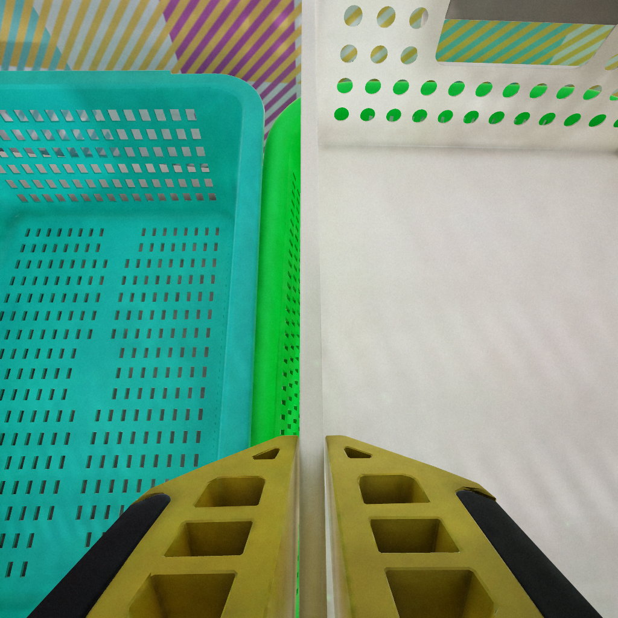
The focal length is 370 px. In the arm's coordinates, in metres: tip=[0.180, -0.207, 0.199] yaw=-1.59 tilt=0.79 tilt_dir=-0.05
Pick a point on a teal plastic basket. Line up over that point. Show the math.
Teal plastic basket: at (239, 187)
Where the gripper would land: (309, 452)
Offset right in the picture ≈ -0.037 m
Offset up in the picture ≈ 0.138 m
Picture right, in the arm's axes = (cos(yaw), sin(yaw)) = (cos(-1.59), sin(-1.59)) = (-0.019, -1.000)
Picture up, in the arm's axes = (-sin(yaw), cos(yaw)) = (1.000, -0.019)
Move = offset right · picture right + offset up · picture up = -0.037 · (-0.019, -1.000) + 0.138 · (1.000, -0.019) = (0.139, 0.034) m
New position = tip + move = (0.180, -0.207) + (0.139, 0.034) = (0.319, -0.173) m
Length of the move = √(0.139² + 0.034²) = 0.143 m
Lined up before the move (within 0.02 m)? 0.143 ≥ 0.02, so no
